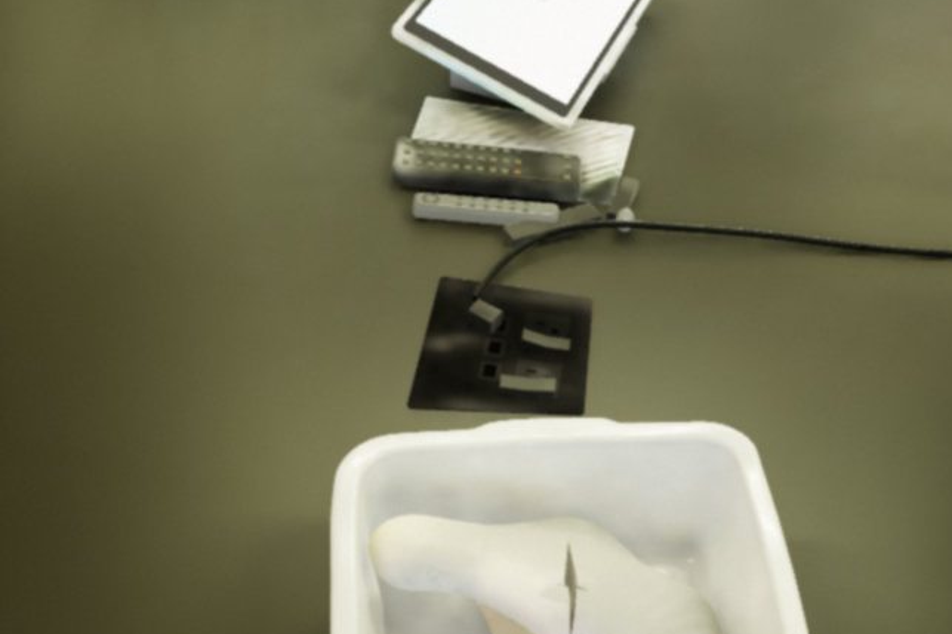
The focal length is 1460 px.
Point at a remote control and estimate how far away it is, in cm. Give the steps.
Pixel: (558, 175)
Edge pixels: (392, 160), (581, 178)
Size in the image = √((581 − 392)² + (178 − 160)²) = 190 px
Real size ≈ 16.1 cm
Distance from the camera = focal length × real size / size in the image = 1460 × 16.1 / 190 = 123.7 cm
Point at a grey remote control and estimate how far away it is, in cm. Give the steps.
Pixel: (490, 215)
Edge pixels: (413, 204), (558, 217)
Size in the image = √((558 − 413)² + (217 − 204)²) = 146 px
Real size ≈ 11.9 cm
Distance from the camera = focal length × real size / size in the image = 1460 × 11.9 / 146 = 119.0 cm
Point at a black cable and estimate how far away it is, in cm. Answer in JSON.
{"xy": [752, 234], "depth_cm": 120.9}
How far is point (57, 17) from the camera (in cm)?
137.9
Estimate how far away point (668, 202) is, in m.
1.25
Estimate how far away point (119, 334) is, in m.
1.10
